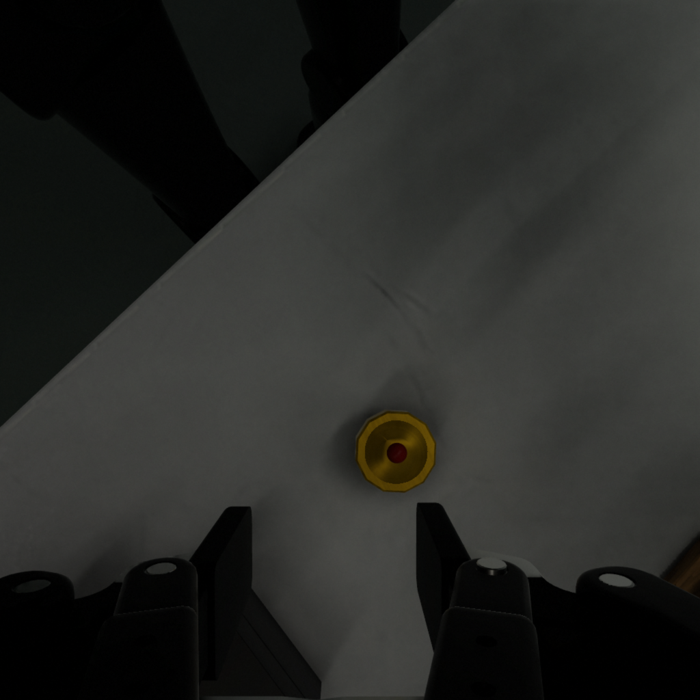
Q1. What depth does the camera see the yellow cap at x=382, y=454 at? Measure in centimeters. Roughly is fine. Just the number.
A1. 21

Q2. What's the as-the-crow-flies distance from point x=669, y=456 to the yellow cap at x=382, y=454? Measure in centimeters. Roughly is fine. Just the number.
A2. 13

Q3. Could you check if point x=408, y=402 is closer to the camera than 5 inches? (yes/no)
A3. no

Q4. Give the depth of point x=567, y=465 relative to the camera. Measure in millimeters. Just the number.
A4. 234

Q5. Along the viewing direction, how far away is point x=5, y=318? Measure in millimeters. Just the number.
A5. 1016

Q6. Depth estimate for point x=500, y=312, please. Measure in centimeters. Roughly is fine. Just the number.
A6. 24

